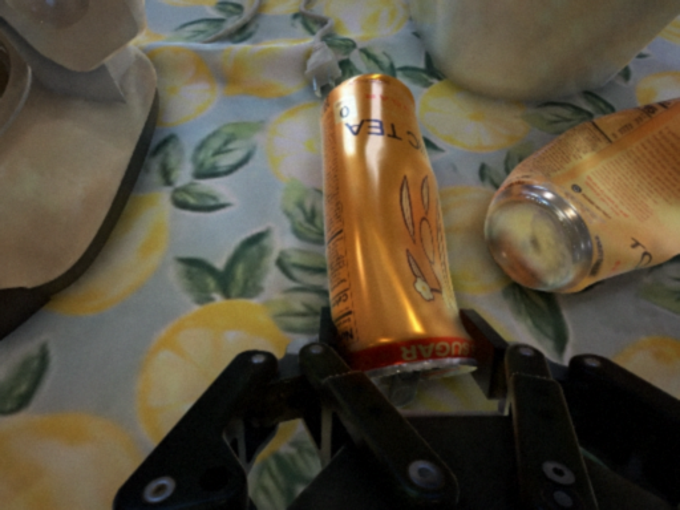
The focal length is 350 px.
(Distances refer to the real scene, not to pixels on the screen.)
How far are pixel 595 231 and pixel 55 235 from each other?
0.243m

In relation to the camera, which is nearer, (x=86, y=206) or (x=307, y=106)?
(x=86, y=206)

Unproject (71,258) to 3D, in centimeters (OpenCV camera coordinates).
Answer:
(-13.2, 0.2, 17.4)

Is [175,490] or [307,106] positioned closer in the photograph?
[175,490]

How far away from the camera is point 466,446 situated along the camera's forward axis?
0.081m

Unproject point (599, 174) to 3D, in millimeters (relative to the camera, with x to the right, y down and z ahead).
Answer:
(141, -44, 193)

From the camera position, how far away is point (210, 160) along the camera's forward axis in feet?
0.745

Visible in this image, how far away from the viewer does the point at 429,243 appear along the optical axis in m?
0.159

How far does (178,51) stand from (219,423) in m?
0.276

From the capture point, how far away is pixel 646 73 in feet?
0.921

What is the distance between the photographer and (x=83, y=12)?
0.479ft

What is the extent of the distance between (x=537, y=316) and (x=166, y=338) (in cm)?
18.7

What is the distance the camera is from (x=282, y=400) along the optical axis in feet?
0.364

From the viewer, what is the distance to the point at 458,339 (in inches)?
4.99

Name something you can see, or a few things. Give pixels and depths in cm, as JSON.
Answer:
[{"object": "copper can", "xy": [415, 310], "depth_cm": 12.5}]

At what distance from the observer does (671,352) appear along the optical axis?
0.580ft

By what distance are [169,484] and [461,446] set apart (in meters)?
0.062

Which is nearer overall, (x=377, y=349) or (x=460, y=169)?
(x=377, y=349)
